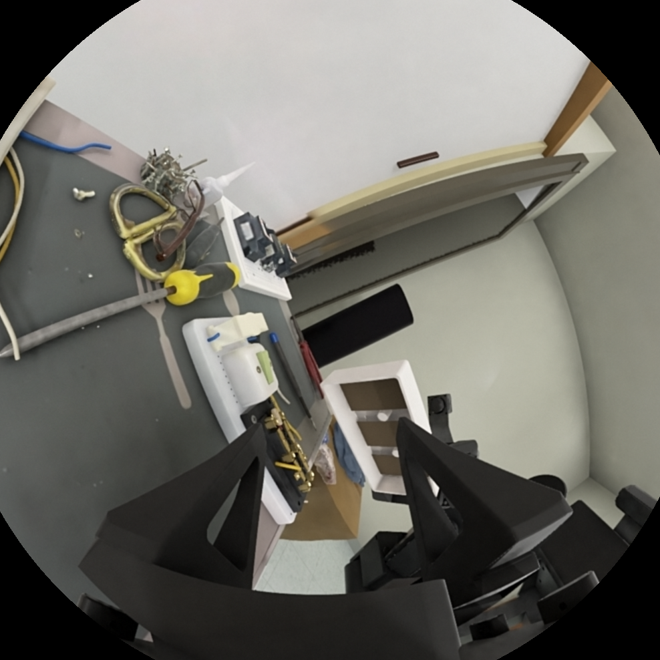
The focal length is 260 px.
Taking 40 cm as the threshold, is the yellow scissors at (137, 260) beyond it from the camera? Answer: no
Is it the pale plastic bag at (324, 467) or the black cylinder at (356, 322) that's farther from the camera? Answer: the black cylinder
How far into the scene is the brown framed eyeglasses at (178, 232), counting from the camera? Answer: 20.8 cm
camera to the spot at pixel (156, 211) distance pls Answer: 21.5 cm
